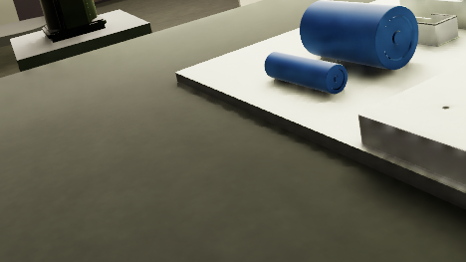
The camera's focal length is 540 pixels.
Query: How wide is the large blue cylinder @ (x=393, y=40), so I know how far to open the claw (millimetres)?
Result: 32
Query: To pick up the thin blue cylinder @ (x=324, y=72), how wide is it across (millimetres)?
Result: 15
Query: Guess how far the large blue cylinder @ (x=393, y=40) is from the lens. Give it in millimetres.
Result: 275
